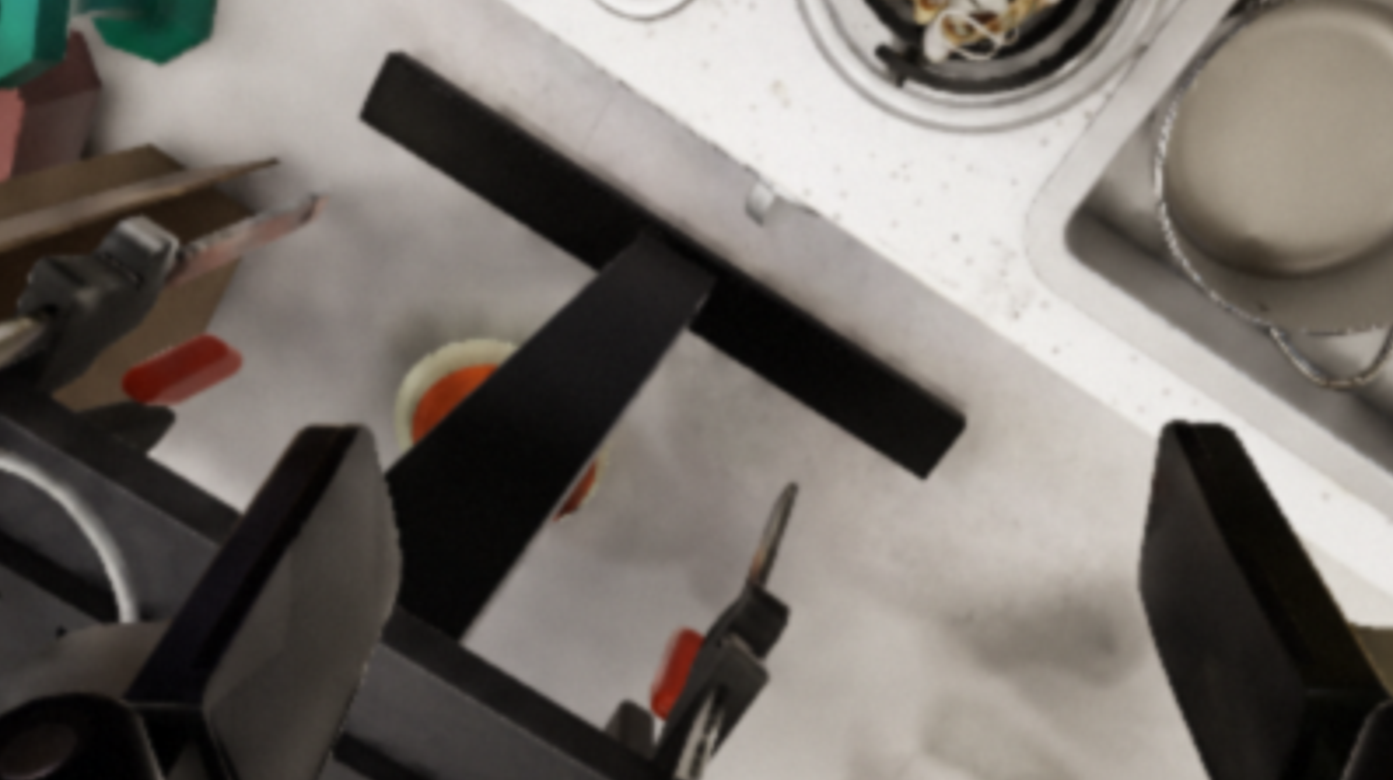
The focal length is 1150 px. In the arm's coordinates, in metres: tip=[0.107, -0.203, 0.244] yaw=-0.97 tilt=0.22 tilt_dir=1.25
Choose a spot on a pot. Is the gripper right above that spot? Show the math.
Pot: at (1352, 173)
Spot straight below the gripper: (899, 98)
Error right in the image ≈ 0.184 m
Error up in the image ≈ -0.036 m
Image right, in the arm's axes = (cos(yaw), sin(yaw)) = (cos(-0.97), sin(-0.97)) = (0.565, -0.825)
Image up, in the arm's axes = (-sin(yaw), cos(yaw)) = (0.825, 0.565)
Move = error right · image right + error up · image up = 0.184 · (0.565, -0.825) + (-0.036) · (0.825, 0.565) = (0.074, -0.172) m
Goal = tip + move = (0.107, -0.203) + (0.074, -0.172) = (0.181, -0.375) m
Distance to move = √(0.074² + (-0.172)²) = 0.187 m
Lined up (within 0.02 m)? 0.187 ≥ 0.02, so no
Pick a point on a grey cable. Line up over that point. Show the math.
Grey cable: at (47, 480)
Spot straight below the gripper: (899, 98)
Error right in the image ≈ -0.233 m
Error up in the image ≈ -0.092 m
Image right, in the arm's axes = (cos(yaw), sin(yaw)) = (cos(-0.97), sin(-0.97)) = (0.565, -0.825)
Image up, in the arm's axes = (-sin(yaw), cos(yaw)) = (0.825, 0.565)
Move = error right · image right + error up · image up = -0.233 · (0.565, -0.825) + (-0.092) · (0.825, 0.565) = (-0.208, 0.140) m
Goal = tip + move = (0.107, -0.203) + (-0.208, 0.140) = (-0.101, -0.063) m
Distance to move = √((-0.208)² + 0.140²) = 0.251 m
Lined up to begin with (within 0.02 m)? 0.251 ≥ 0.02, so no
